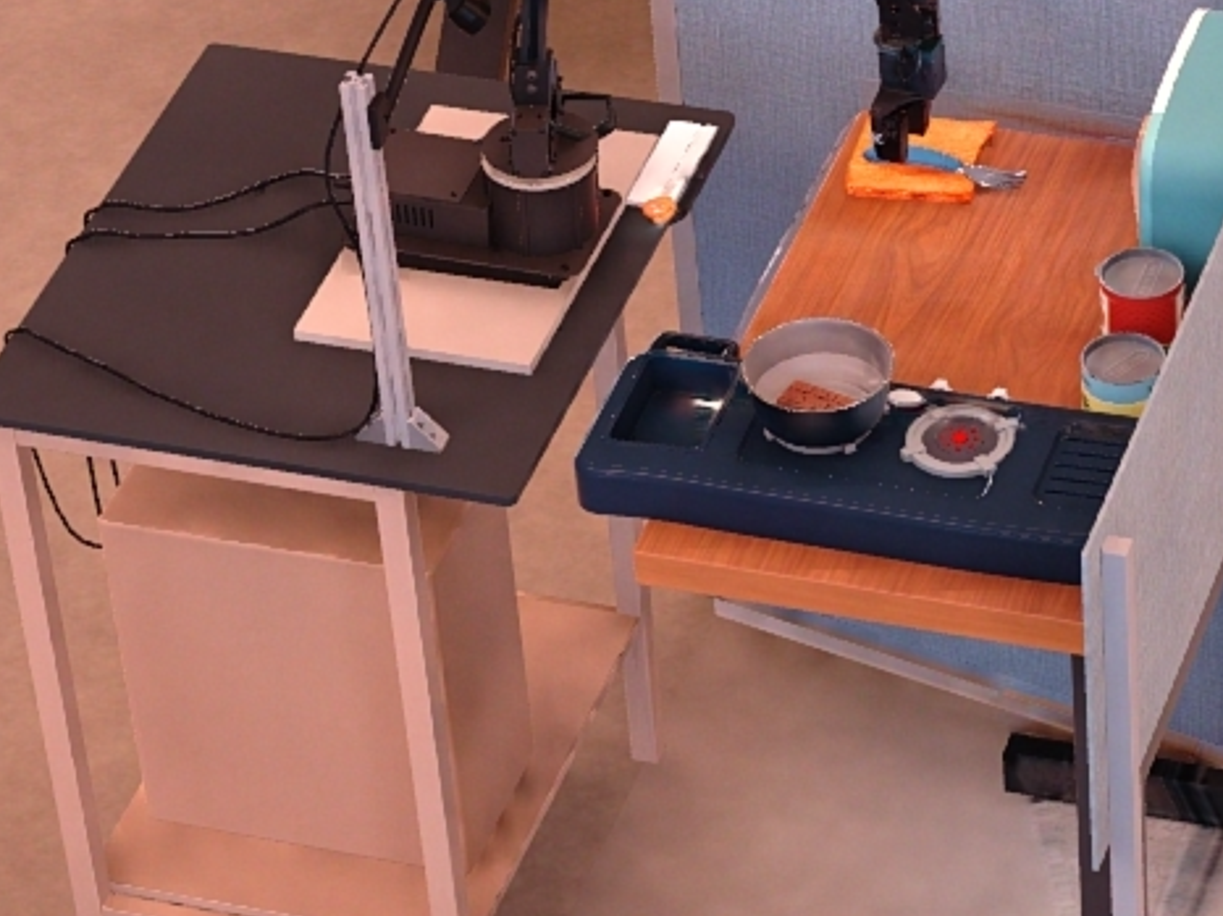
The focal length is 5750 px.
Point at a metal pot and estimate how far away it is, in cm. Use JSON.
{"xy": [841, 347], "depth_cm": 443.0}
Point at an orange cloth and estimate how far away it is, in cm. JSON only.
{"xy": [891, 187], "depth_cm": 469.7}
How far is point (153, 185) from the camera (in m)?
4.815
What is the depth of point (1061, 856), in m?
5.122
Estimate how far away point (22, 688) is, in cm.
542.5
